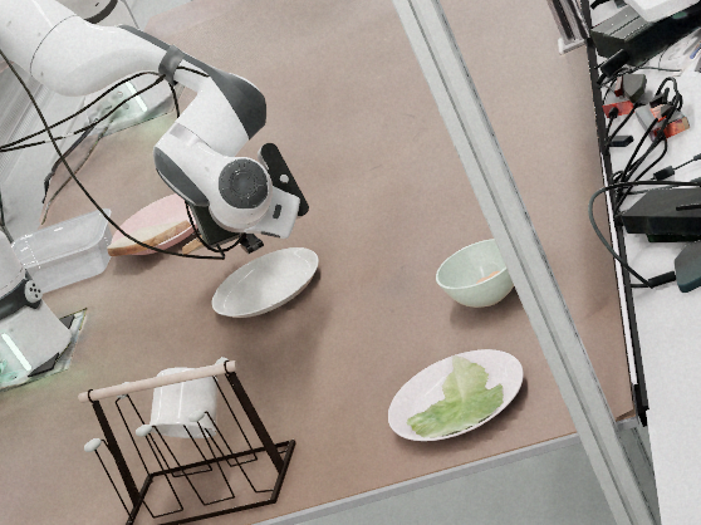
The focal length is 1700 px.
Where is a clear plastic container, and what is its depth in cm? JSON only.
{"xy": [59, 243], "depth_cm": 308.8}
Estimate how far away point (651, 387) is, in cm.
207.3
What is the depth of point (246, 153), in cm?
327.3
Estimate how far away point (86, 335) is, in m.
2.860
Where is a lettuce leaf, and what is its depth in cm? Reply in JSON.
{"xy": [465, 398], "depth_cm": 219.2}
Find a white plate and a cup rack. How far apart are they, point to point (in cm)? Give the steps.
White plate: at (277, 283), depth ≈ 272.0 cm
Cup rack: at (133, 492), depth ≈ 229.8 cm
Offset across the image ≈ 32.8 cm
Depth offset = 272.0 - 229.8 = 42.2 cm
Straight-line distance = sqrt(offset across the image^2 + depth offset^2) = sqrt(32.8^2 + 42.2^2) = 53.4 cm
